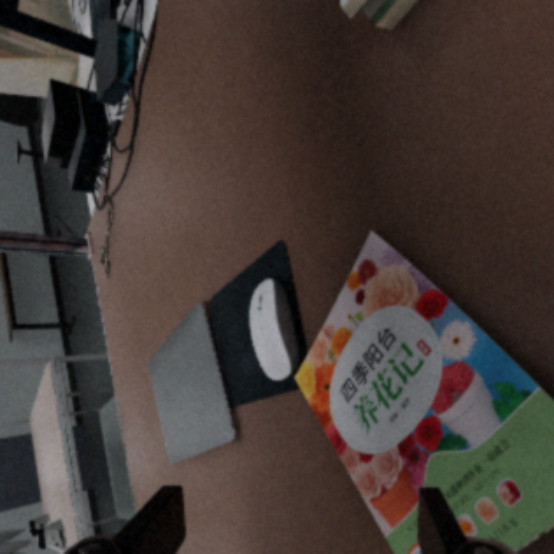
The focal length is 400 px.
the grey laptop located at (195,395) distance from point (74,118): 29.7 in
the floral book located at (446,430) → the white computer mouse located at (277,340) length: 8.2 in
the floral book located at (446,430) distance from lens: 10.0 in
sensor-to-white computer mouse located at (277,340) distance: 16.6 in
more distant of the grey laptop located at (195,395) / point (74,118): point (74,118)
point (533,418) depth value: 8.1 in
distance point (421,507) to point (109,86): 38.8 in
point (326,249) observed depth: 15.9 in
